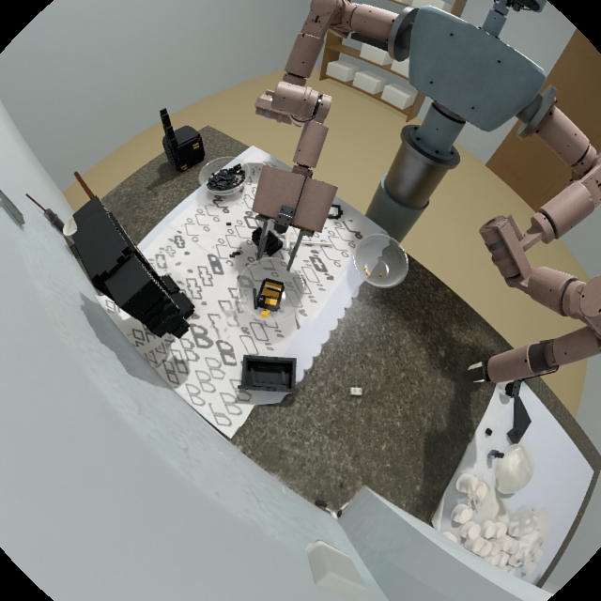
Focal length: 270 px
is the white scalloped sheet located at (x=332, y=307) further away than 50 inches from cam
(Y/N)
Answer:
N
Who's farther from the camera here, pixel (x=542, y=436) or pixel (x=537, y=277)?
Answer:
pixel (x=542, y=436)
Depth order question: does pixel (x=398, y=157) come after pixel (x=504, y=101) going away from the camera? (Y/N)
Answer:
Y
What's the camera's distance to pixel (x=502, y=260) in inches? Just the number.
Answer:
16.2
